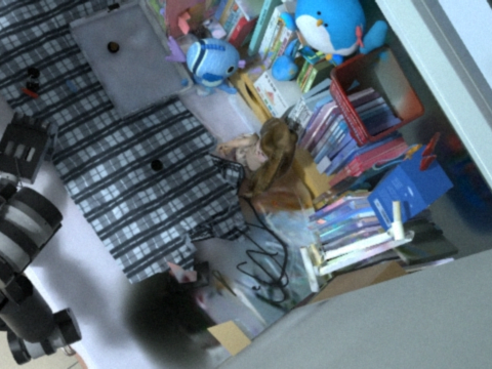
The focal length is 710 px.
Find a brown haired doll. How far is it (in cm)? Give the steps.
Pixel: (276, 141)
Edges: (252, 134), (279, 179)
Size in pixels = sqrt((279 - 252)^2 + (179 - 134)^2) = 52 px
Physical size: about 14.1 cm
Distance = focal length * physical size / size in pixels = 710 * 14.1 / 52 = 192.5 cm
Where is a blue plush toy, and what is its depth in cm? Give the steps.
Pixel: (206, 70)
Edges: (171, 52), (236, 69)
Size in pixels = sqrt((236 - 171)^2 + (69 - 52)^2) = 67 px
Physical size: about 17.9 cm
Distance = focal length * physical size / size in pixels = 710 * 17.9 / 67 = 189.7 cm
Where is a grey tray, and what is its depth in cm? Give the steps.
Pixel: (140, 33)
Edges: (103, 9), (158, 103)
Size in pixels = sqrt((158 - 103)^2 + (103 - 9)^2) = 109 px
Physical size: about 30.9 cm
Distance = focal length * physical size / size in pixels = 710 * 30.9 / 109 = 201.3 cm
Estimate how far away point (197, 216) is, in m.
1.897
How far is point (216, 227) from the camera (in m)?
1.887
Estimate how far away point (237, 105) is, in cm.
203.0
